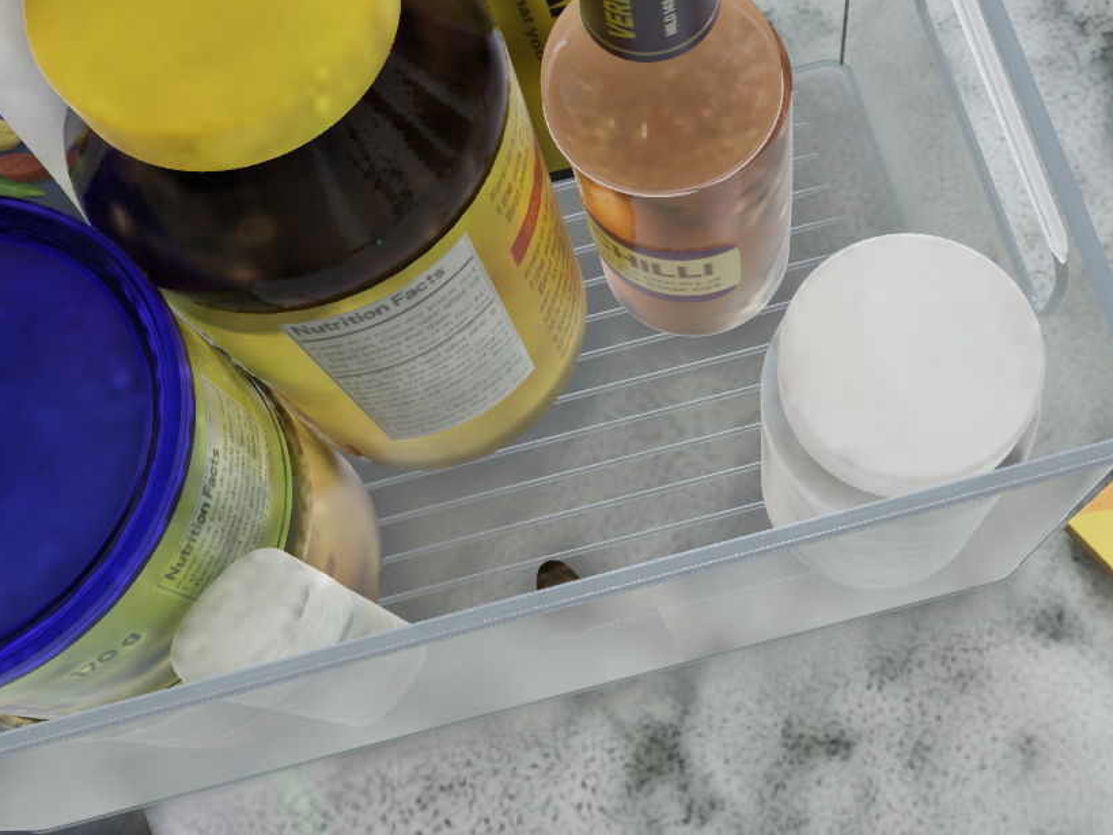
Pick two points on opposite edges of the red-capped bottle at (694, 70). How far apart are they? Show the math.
Real size ≈ 4.9 cm
Opposite edges: (543, 113), (784, 46)
Size in the image = √((784 − 543)² + (113 − 46)²) = 250 px
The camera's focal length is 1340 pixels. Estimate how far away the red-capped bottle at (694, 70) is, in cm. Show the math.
Distance = focal length × real size / size in the image = 1340 × 4.9 / 250 = 26.3 cm
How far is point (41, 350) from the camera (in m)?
0.226
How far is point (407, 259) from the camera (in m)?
0.230
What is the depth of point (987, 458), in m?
0.229
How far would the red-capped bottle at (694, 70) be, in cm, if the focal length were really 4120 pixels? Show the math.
Distance = focal length × real size / size in the image = 4120 × 4.9 / 250 = 80.8 cm
